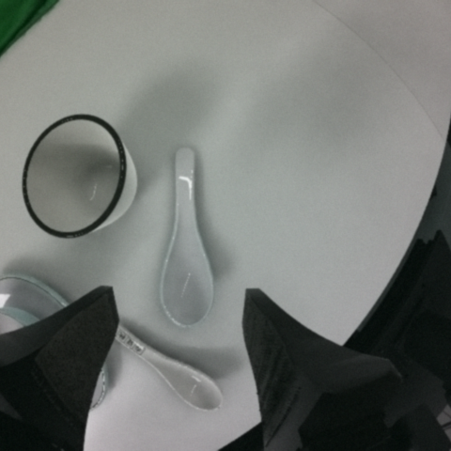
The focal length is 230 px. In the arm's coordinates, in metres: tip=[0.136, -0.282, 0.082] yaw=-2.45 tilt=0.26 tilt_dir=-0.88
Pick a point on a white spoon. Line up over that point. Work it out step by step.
White spoon: pixel (205, 386)
Going straight down, the gripper lands at: (188, 265)
Gap right in the image ~ 0.015 m
Gap up in the image ~ -0.123 m
Image right, in the arm's axes = (cos(yaw), sin(yaw)) = (cos(-2.45), sin(-2.45)) = (-0.770, -0.638)
Image up, in the arm's axes = (-sin(yaw), cos(yaw)) = (0.638, -0.770)
Move = gap right * image right + gap up * image up = 0.015 * (-0.770, -0.638) + (-0.123) * (0.638, -0.770) = (-0.090, 0.085) m
Goal = tip + move = (0.136, -0.282) + (-0.090, 0.085) = (0.046, -0.197) m
Length of the move = sqrt((-0.090)**2 + 0.085**2) = 0.124 m
Lined up before the move (within 0.02 m)? 0.124 >= 0.02, so no
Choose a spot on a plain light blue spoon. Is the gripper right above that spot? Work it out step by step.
Plain light blue spoon: pixel (181, 282)
Going straight down, the gripper lands at: (188, 265)
Gap right in the image ~ -0.005 m
Gap up in the image ~ -0.014 m
Image right, in the arm's axes = (cos(yaw), sin(yaw)) = (cos(-2.45), sin(-2.45)) = (-0.770, -0.638)
Image up, in the arm's axes = (-sin(yaw), cos(yaw)) = (0.638, -0.770)
Move = gap right * image right + gap up * image up = -0.005 * (-0.770, -0.638) + (-0.014) * (0.638, -0.770) = (-0.005, 0.014) m
Goal = tip + move = (0.136, -0.282) + (-0.005, 0.014) = (0.131, -0.268) m
Length of the move = sqrt((-0.005)**2 + 0.014**2) = 0.015 m
Lined up (within 0.02 m)? 0.015 < 0.02, so yes
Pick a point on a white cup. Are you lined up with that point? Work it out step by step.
White cup: pixel (59, 185)
Going straight down, the gripper lands at: (188, 265)
Gap right in the image ~ -0.098 m
Gap up in the image ~ 0.065 m
Image right, in the arm's axes = (cos(yaw), sin(yaw)) = (cos(-2.45), sin(-2.45)) = (-0.770, -0.638)
Image up, in the arm's axes = (-sin(yaw), cos(yaw)) = (0.638, -0.770)
Move = gap right * image right + gap up * image up = -0.098 * (-0.770, -0.638) + 0.065 * (0.638, -0.770) = (0.117, 0.012) m
Goal = tip + move = (0.136, -0.282) + (0.117, 0.012) = (0.253, -0.270) m
Length of the move = sqrt(0.117**2 + 0.012**2) = 0.118 m
Lined up (within 0.02 m)? 0.118 >= 0.02, so no
